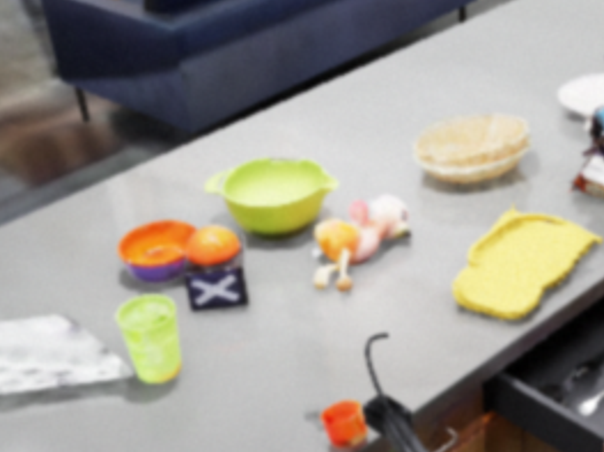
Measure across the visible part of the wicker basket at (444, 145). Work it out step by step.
True size: about 21.7 cm
Edges: (415, 149), (527, 132)
Size in the image = sqrt((527 - 415)^2 + (149 - 132)^2) = 113 px
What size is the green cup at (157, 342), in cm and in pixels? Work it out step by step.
True size: about 13.4 cm
Edges: (139, 296), (171, 378)
Size in the image = sqrt((171 - 139)^2 + (378 - 296)^2) = 88 px
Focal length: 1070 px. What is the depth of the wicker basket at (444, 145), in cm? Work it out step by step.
Depth = focal length * true size / size in the image = 1070 * 21.7 / 113 = 205.5 cm
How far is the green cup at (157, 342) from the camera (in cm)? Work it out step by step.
Depth = focal length * true size / size in the image = 1070 * 13.4 / 88 = 162.9 cm
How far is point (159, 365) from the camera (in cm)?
158.9
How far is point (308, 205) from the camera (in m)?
1.880
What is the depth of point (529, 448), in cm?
183.0
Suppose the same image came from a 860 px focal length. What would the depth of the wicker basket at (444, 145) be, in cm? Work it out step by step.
Depth = focal length * true size / size in the image = 860 * 21.7 / 113 = 165.2 cm
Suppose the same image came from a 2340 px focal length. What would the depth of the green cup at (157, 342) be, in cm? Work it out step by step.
Depth = focal length * true size / size in the image = 2340 * 13.4 / 88 = 356.3 cm
